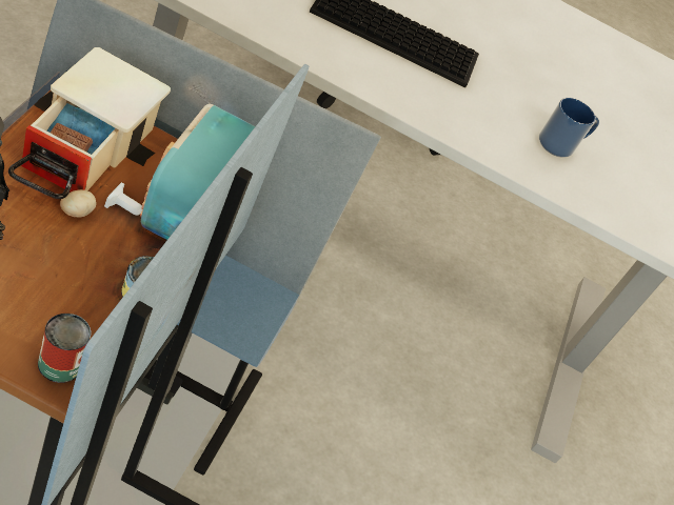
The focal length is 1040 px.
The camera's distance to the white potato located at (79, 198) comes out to 1.63 meters.
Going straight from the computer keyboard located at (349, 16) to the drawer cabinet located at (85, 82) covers 0.65 meters.
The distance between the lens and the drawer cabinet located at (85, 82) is 1.71 meters.
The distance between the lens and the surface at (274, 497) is 2.20 meters.
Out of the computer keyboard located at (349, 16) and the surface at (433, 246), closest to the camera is the computer keyboard located at (349, 16).
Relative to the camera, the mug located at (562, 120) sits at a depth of 2.04 meters.
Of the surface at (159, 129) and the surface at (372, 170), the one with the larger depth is the surface at (372, 170).
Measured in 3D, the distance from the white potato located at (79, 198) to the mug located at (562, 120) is 0.96 meters.
